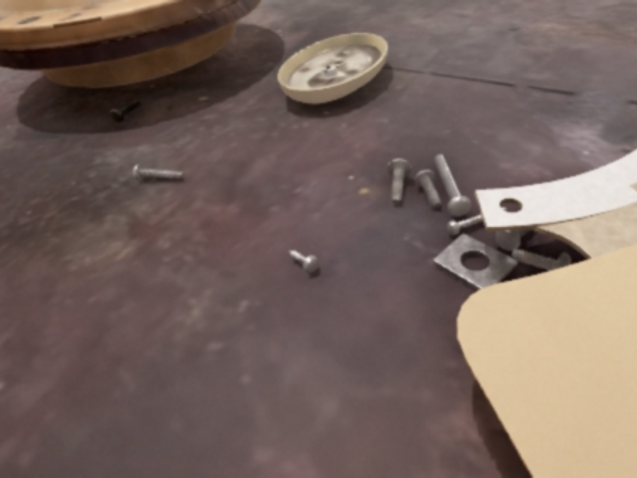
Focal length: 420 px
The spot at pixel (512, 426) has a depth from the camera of 8.2 cm.
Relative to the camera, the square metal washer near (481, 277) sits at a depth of 13.7 cm.
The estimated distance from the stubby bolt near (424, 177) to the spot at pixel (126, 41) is 18.5 cm.
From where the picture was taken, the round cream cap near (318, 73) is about 26.0 cm away.
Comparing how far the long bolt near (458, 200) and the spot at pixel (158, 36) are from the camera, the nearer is the long bolt near (458, 200).
